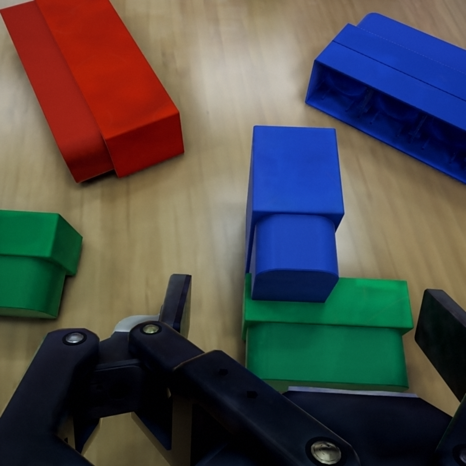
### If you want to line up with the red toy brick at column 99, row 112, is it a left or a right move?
Left

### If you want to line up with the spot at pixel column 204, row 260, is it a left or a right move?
Left

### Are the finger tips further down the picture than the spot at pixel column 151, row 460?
No

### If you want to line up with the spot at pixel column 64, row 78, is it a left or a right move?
Left

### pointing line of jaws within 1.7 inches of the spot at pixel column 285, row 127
No

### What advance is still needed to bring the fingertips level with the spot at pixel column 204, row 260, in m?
Roughly 0.033 metres

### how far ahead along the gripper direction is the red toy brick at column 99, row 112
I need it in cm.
Roughly 5.5 centimetres

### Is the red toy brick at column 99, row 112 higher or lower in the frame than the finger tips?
Higher

